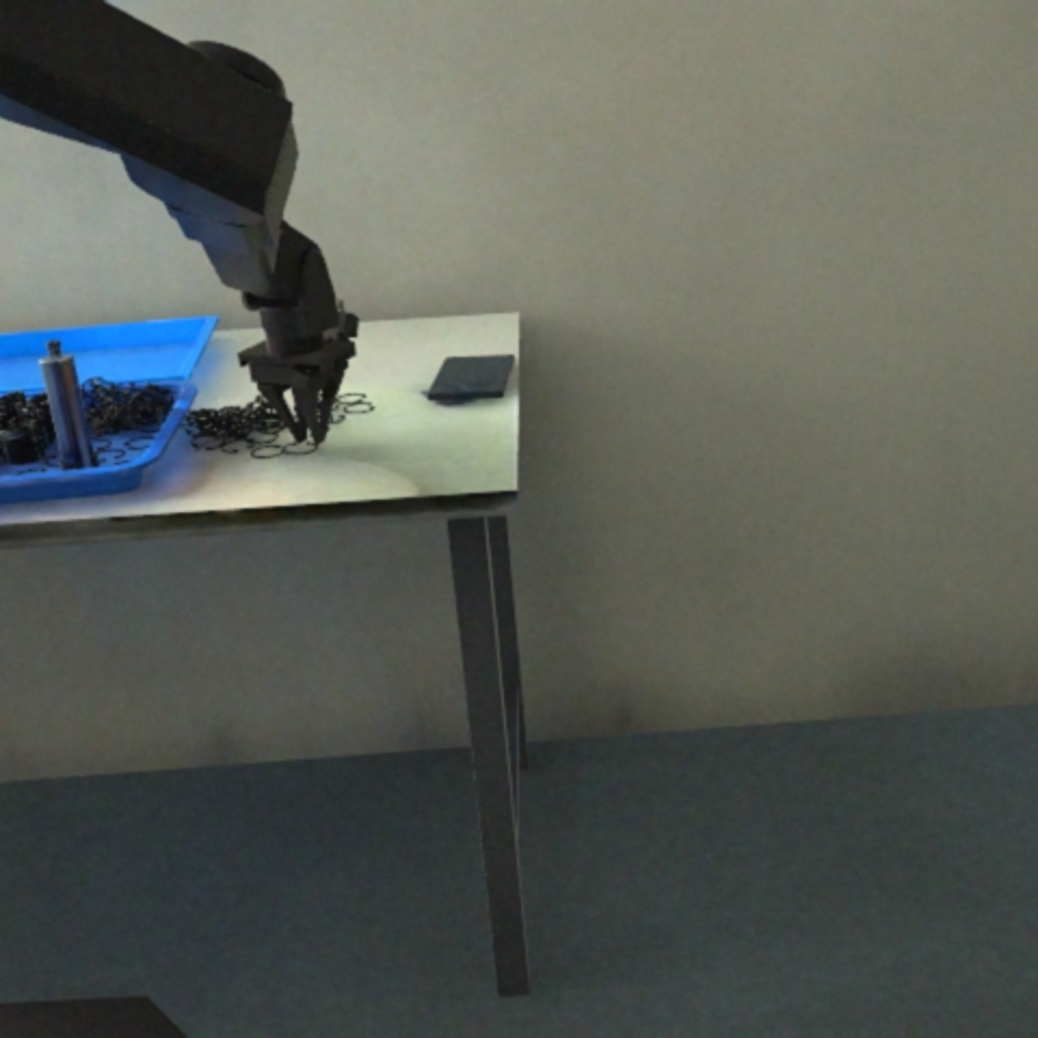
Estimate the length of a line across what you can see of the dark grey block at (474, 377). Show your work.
True size ≈ 9.1 cm
Endpoints: (435, 377), (509, 377)
Size in the image = 509 - 435 = 74 px
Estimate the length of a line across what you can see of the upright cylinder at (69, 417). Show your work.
True size ≈ 12.3 cm
Endpoints: (51, 339), (79, 460)
Size in the image = √((79 - 51)² + (460 - 339)²) = 124 px
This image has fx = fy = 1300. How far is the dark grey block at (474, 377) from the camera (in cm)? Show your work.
Distance from the camera = focal length × true size / size in the image = 1300 × 9.1 / 74 = 159.9 cm
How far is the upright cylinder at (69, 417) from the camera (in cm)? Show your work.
Distance from the camera = focal length × true size / size in the image = 1300 × 12.3 / 124 = 129.0 cm
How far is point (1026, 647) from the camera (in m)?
2.15
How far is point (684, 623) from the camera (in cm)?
209.1
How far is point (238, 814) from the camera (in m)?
2.01
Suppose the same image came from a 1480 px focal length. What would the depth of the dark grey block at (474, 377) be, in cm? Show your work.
Distance from the camera = focal length × true size / size in the image = 1480 × 9.1 / 74 = 182.0 cm
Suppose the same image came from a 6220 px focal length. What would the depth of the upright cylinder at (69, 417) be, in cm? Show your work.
Distance from the camera = focal length × true size / size in the image = 6220 × 12.3 / 124 = 617.0 cm
